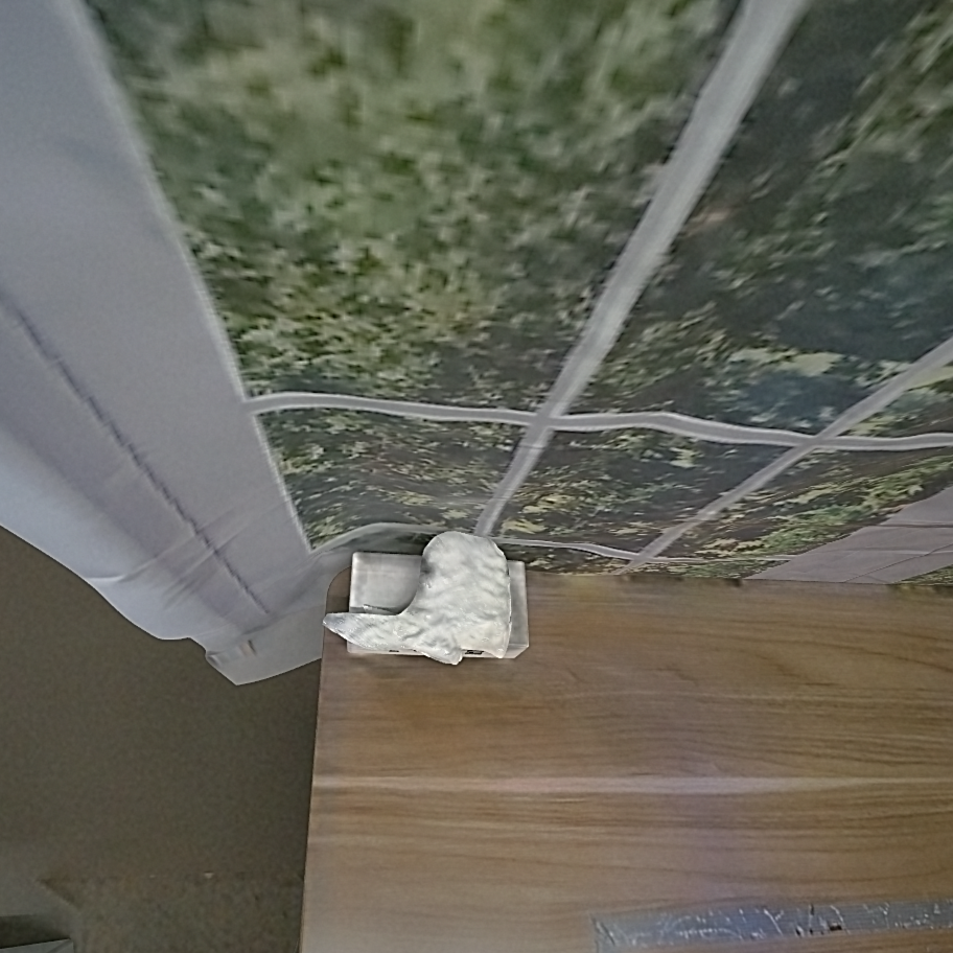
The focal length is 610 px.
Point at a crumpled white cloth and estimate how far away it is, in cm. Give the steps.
Pixel: (475, 599)
Edge pixels: (412, 649), (433, 538)
Size in pixels = √((433 − 412)² + (649 − 538)²) = 113 px
True size ≈ 8.5 cm
Depth = focal length × true size ÷ size in pixels = 610 × 8.5 ÷ 113 = 45.9 cm
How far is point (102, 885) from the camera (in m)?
1.132
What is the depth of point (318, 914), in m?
0.425
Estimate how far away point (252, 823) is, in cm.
120.3
